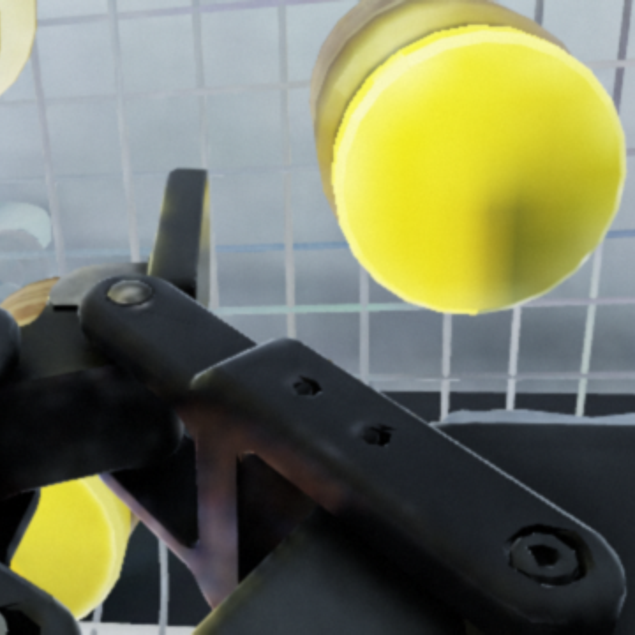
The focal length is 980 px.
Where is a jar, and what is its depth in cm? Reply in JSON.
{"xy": [420, 171], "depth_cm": 21.3}
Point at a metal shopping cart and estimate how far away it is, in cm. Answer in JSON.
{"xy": [11, 244], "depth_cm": 64.8}
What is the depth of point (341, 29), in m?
0.282
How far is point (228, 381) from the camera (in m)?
0.093
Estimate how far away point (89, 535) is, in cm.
25.2
